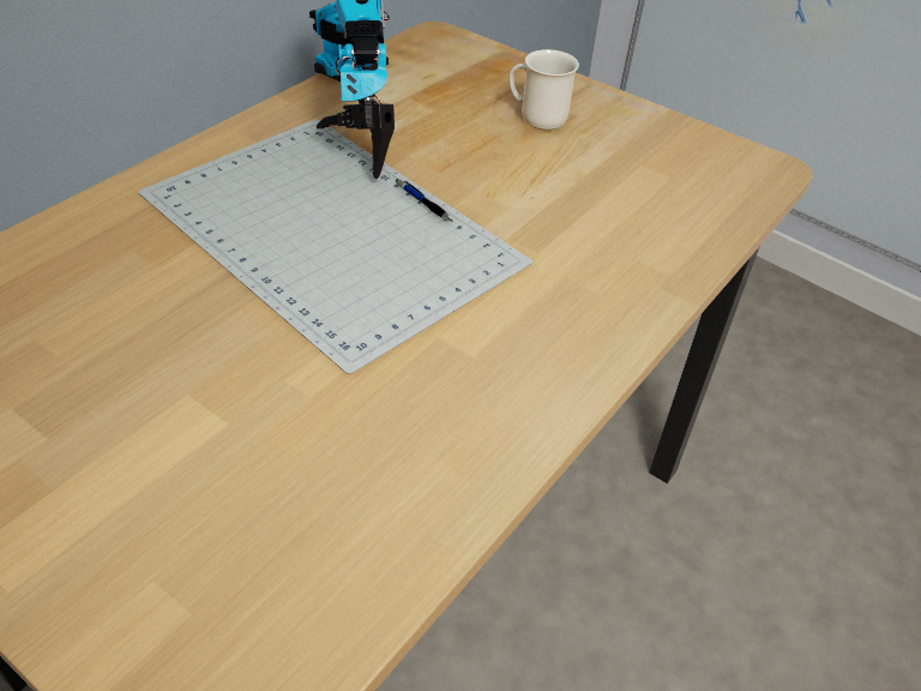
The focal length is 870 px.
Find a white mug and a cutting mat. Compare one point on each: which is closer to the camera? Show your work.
White mug: at (549, 103), depth ≈ 132.1 cm
Cutting mat: at (299, 227), depth ≈ 114.6 cm
Comparison: 114.6 < 132.1
Closer to the camera: cutting mat
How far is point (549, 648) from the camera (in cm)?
154.4
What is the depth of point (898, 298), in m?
2.179
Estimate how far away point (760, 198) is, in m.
1.256
